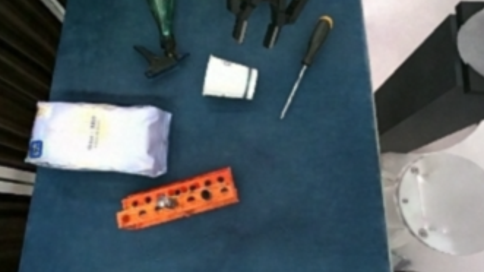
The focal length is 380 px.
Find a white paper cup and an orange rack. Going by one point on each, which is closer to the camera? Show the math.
White paper cup: pixel (233, 84), depth ~ 65.4 cm
Orange rack: pixel (154, 217), depth ~ 56.8 cm
Comparison: 56.8 < 65.4
Closer: orange rack
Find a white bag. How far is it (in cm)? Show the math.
Position in the image: (101, 145)
Edge pixels: (32, 131), (167, 142)
Span in pixels = sqrt((167 - 32)**2 + (142 - 131)**2) = 135 px
True span ~ 25.0 cm
Distance = focal length * true span / span in pixels = 380 * 25.0 / 135 = 70.4 cm
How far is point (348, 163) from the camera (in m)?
0.638
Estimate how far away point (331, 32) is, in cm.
71.8
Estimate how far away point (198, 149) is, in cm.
68.1
